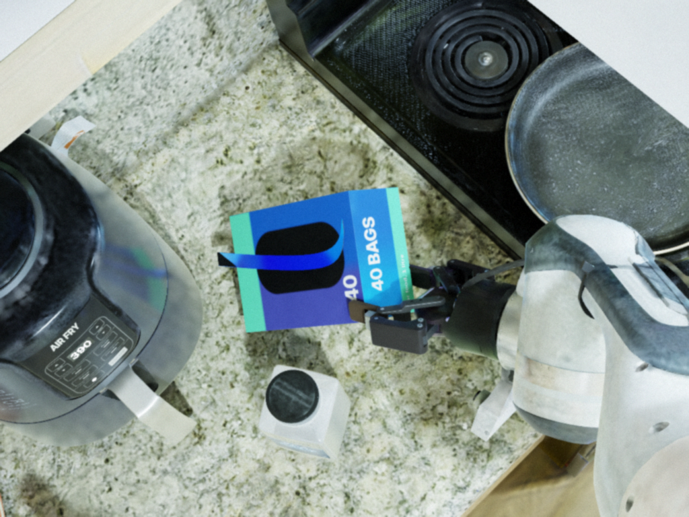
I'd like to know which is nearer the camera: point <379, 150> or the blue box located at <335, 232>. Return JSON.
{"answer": "blue box located at <335, 232>"}
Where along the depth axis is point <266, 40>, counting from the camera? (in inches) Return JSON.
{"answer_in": 51.9}
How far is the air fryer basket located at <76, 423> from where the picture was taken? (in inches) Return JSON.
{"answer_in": 41.3}
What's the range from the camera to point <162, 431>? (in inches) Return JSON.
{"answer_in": 41.8}
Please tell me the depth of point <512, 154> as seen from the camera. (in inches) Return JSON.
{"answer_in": 44.5}
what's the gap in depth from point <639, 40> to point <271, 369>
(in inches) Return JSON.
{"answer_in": 24.2}
